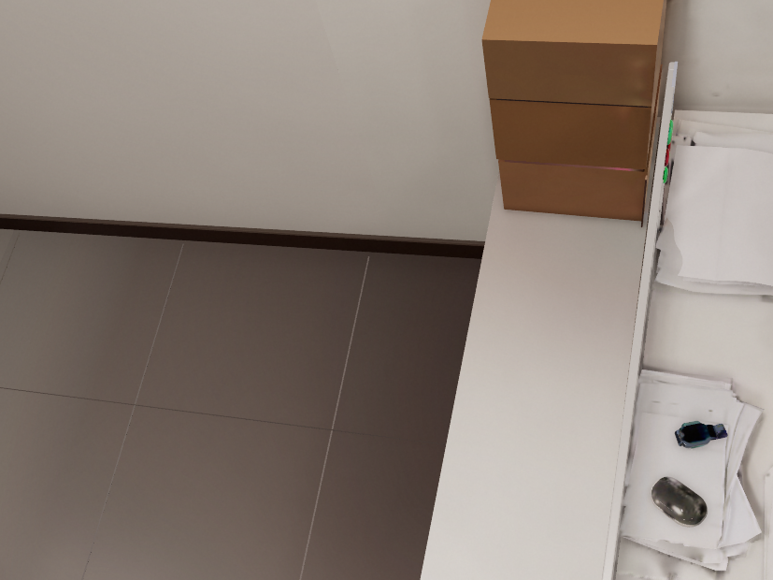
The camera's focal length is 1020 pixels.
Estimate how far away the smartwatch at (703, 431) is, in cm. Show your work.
Actual size ≈ 8.9 cm
Opposite edges: (675, 438), (725, 427)
Apparent size = √((725 − 675)² + (438 − 427)²) = 51 px
Distance = focal length × actual size / apparent size = 1020 × 8.9 / 51 = 178.0 cm
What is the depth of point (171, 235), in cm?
321.5
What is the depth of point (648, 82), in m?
1.715
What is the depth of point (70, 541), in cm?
284.2
